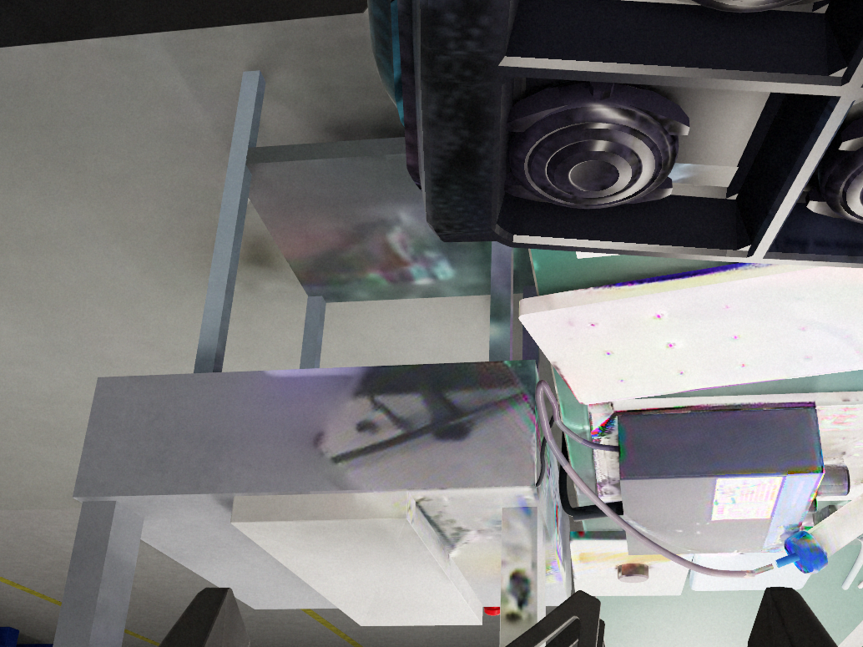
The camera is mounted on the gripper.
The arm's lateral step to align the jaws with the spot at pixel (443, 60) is one centimetre to the left.
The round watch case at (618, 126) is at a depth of twenty-two centimetres.
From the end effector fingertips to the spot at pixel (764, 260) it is sixteen centimetres.
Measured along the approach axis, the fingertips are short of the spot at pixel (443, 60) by twelve centimetres.
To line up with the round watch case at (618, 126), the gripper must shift right.
